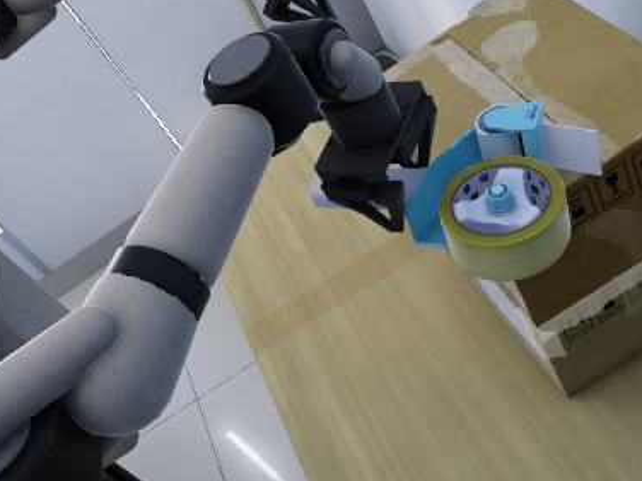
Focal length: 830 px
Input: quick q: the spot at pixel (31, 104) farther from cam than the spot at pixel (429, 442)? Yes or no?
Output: yes
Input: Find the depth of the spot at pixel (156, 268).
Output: ~468 mm
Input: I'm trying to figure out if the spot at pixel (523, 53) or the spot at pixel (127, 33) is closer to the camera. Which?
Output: the spot at pixel (523, 53)
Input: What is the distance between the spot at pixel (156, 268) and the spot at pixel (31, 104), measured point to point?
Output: ~2095 mm
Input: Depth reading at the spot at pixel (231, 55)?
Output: ~554 mm
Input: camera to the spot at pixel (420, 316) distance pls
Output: ~1168 mm
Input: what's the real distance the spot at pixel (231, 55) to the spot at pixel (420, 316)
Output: ~685 mm
